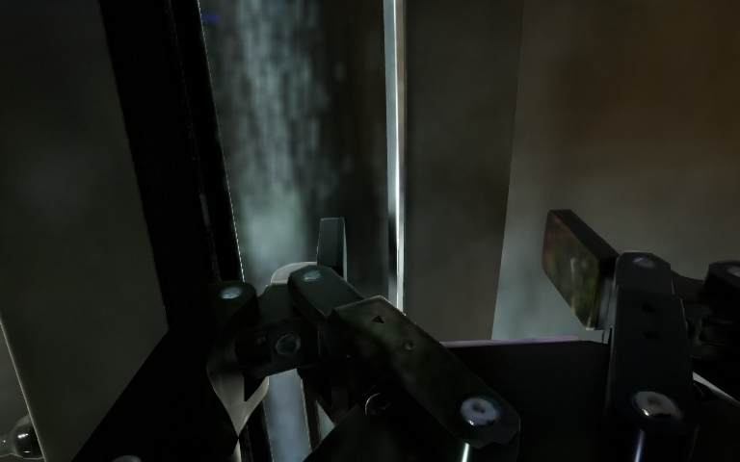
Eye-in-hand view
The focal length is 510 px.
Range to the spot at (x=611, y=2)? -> ~21.1 cm.
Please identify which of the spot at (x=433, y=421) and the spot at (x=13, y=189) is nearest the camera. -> The spot at (x=433, y=421).
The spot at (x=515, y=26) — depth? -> ~13.1 cm.
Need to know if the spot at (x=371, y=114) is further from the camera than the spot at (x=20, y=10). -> Yes.
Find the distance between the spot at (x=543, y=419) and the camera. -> ~7.9 cm.
